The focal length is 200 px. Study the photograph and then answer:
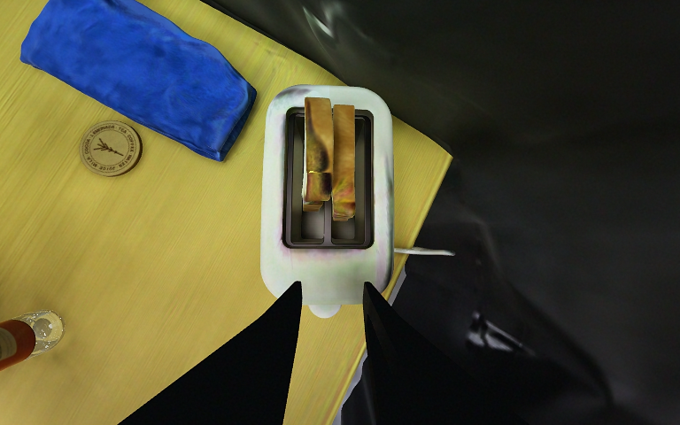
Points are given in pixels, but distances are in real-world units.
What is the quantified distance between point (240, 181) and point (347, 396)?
3.969 ft

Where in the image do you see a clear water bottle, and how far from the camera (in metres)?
(15, 341), 0.268 metres

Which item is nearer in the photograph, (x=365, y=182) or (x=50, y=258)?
(x=365, y=182)

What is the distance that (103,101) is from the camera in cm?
32.1

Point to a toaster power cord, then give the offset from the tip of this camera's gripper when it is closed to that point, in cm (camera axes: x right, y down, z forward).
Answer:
(398,251), offset (10.4, 2.5, 24.3)

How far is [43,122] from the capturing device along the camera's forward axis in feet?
1.122

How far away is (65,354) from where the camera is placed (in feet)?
1.042

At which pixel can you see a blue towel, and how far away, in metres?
[164,96], 0.322 metres

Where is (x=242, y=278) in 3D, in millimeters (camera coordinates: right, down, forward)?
(-164, 110, 341)

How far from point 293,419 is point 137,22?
2.265 feet

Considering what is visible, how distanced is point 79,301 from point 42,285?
0.206 feet

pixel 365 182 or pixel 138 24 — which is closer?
pixel 365 182

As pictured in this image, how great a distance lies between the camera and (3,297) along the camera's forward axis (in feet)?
1.046

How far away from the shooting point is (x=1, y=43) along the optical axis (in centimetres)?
34.8

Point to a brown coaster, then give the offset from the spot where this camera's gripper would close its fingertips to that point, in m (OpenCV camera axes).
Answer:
(101,145), offset (-0.392, -0.152, 0.233)

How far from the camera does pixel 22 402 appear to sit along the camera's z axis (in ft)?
1.015

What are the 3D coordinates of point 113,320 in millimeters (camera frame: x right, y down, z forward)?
(-361, 172, 325)

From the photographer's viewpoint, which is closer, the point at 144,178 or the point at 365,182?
the point at 365,182

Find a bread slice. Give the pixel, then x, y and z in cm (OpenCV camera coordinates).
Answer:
[319,191], at (-1.6, -1.6, 15.9)

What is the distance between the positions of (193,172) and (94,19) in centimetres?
27.2

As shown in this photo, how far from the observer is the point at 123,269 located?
331 mm

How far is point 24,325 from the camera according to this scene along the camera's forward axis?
0.927 feet
